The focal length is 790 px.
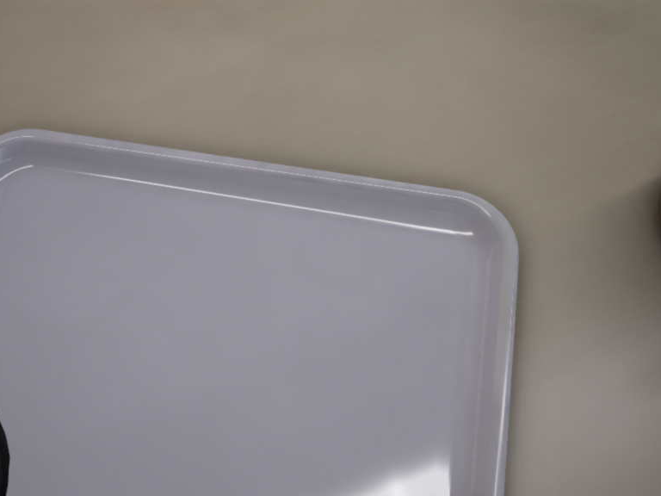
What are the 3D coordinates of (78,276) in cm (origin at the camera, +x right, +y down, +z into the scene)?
(-11.4, 1.3, 35.4)

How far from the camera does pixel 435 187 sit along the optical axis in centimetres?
38.2

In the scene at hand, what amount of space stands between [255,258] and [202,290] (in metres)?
0.03

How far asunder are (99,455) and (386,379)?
122mm

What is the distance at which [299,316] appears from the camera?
13.66 inches

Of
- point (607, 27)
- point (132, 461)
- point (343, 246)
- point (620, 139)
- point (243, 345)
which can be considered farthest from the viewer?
point (607, 27)

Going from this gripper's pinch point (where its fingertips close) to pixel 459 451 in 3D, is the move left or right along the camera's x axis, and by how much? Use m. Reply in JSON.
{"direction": "right", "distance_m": 0.049}

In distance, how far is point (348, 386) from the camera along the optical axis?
33.3cm

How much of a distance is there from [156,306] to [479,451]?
0.15m

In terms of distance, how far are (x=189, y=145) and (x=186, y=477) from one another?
0.16 meters

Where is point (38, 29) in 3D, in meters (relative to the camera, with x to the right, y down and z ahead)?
(-0.158, -0.118, 0.423)

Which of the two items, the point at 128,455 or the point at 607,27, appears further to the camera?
the point at 607,27

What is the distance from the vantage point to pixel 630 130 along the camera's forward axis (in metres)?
0.40

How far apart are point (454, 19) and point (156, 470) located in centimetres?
27.7

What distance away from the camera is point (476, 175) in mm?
386

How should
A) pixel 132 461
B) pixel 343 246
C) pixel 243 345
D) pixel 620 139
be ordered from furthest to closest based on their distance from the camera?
1. pixel 620 139
2. pixel 343 246
3. pixel 243 345
4. pixel 132 461

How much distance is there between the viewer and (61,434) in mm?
322

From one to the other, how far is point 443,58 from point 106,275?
8.09 inches

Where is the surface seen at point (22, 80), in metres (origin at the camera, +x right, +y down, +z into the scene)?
(-0.160, -0.087, 0.408)

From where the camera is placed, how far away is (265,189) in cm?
37.2

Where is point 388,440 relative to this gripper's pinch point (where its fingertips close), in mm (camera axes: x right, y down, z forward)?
(21, 51, 209)

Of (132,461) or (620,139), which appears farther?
(620,139)

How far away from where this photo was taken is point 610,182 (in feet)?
1.26

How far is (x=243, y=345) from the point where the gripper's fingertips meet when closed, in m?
0.23

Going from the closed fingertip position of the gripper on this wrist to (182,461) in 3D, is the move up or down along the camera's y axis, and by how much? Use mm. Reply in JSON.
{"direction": "down", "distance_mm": 59}

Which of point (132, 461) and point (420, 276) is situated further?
point (420, 276)

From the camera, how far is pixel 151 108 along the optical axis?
0.40 meters
